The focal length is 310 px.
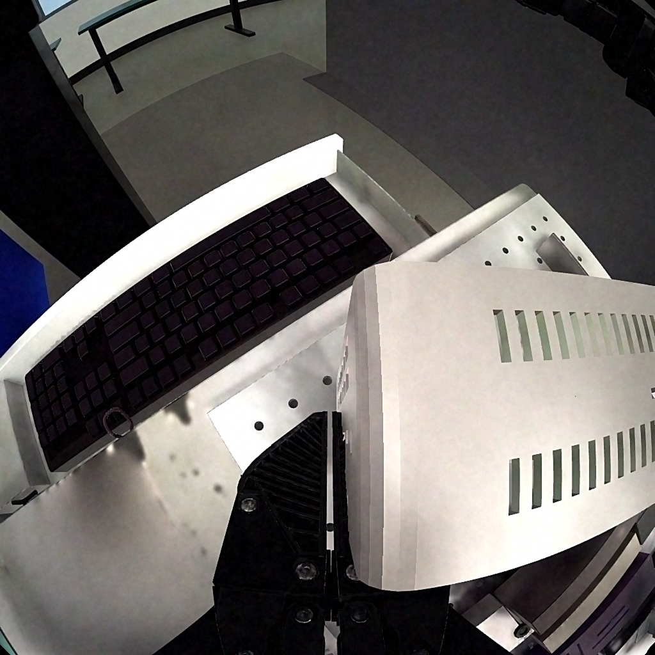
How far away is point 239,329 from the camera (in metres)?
0.263

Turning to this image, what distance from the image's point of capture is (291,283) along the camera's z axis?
28.4cm

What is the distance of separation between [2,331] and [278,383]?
76.2 cm

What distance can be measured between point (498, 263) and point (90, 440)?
399 millimetres

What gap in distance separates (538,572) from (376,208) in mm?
375

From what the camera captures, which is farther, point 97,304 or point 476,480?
point 97,304

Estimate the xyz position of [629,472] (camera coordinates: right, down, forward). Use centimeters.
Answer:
(6.4, 3.1, 3.9)

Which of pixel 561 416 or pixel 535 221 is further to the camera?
pixel 535 221

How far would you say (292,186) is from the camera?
0.347m

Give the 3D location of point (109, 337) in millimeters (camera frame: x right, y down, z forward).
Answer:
(-219, 10, 264)

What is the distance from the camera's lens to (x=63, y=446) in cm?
22.8

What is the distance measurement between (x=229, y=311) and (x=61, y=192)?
293mm

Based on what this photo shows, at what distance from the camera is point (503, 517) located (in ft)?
0.129

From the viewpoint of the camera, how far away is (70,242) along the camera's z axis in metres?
0.333

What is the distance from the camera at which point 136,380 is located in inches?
9.88

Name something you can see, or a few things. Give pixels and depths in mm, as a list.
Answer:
- dark grey rectangular block [560, 260]: 201 mm

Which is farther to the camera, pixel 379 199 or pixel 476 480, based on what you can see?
pixel 379 199

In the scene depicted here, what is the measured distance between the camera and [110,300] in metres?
0.301
